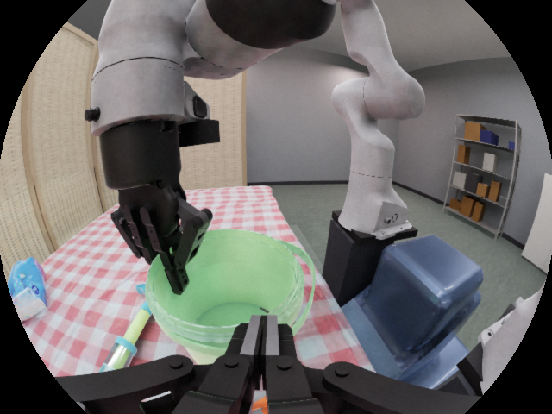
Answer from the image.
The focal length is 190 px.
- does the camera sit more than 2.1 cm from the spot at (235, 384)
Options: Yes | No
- Yes
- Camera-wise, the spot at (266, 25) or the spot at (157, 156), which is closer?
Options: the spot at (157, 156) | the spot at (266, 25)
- the spot at (266, 25)
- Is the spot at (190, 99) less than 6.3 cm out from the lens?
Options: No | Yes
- No
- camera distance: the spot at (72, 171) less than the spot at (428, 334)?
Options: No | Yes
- No
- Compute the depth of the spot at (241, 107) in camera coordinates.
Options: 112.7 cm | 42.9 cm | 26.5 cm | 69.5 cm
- 112.7 cm
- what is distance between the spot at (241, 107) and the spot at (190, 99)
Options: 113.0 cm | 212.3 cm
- 113.0 cm
